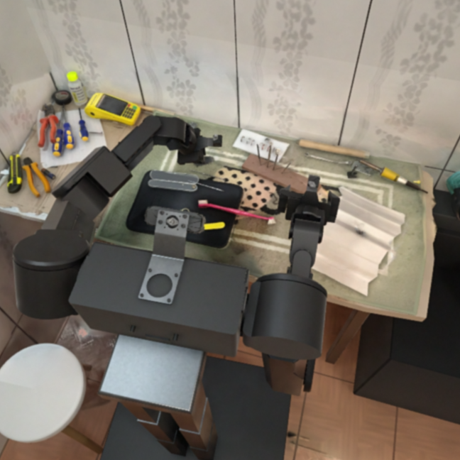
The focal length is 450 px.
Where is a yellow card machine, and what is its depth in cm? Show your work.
Position in the image: (108, 102)
Opposite edges: (88, 102), (139, 115)
Apparent size = √((139 - 88)² + (115 - 102)²) = 53 px
Physical size ≈ 17.0 cm
Depth = focal length × physical size / apparent size = 450 × 17.0 / 53 = 144.3 cm
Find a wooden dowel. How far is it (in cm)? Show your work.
Position in the image: (312, 145)
Opposite edges: (296, 141), (369, 155)
Apparent size = √((369 - 296)² + (155 - 141)²) = 74 px
Physical size ≈ 23.2 cm
Depth = focal length × physical size / apparent size = 450 × 23.2 / 74 = 141.1 cm
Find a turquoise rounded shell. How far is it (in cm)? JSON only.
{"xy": [454, 182], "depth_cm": 141.4}
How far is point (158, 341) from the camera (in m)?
0.748
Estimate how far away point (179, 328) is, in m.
0.679
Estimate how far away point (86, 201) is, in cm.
106.3
